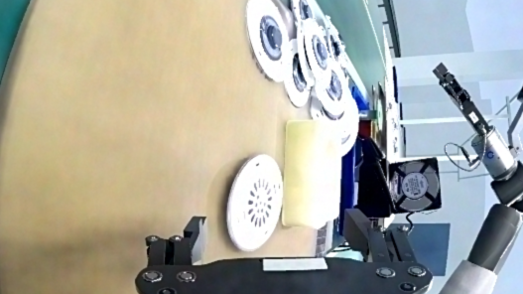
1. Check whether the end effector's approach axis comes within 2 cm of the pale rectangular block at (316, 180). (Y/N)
N
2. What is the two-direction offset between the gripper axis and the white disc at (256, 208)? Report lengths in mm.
left by 11 mm / down by 29 mm
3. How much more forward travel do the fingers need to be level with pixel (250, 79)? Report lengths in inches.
5.4 in
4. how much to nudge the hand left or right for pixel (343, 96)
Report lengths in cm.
right by 11.9 cm
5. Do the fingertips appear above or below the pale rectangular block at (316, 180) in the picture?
below
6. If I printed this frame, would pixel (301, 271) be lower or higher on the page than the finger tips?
lower
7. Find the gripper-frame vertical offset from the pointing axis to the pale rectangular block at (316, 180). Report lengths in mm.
down by 21 mm
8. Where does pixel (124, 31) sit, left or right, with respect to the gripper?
left
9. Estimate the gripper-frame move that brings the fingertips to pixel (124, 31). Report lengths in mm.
left by 84 mm / up by 103 mm / forward by 12 mm
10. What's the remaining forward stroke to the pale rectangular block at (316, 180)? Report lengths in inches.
6.6 in
